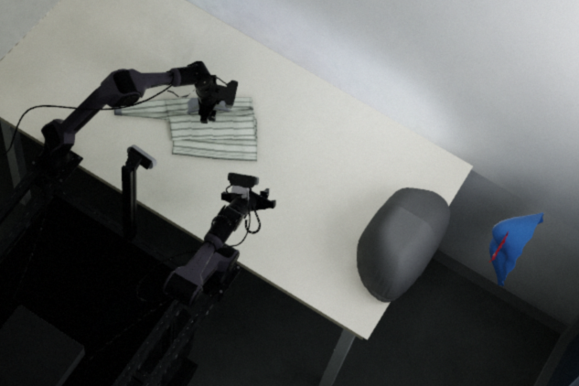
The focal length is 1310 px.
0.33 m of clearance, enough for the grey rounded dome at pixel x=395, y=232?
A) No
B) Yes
B
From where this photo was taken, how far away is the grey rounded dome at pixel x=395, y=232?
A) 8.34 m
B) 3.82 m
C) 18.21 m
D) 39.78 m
B
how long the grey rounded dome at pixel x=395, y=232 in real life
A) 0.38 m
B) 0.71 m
A
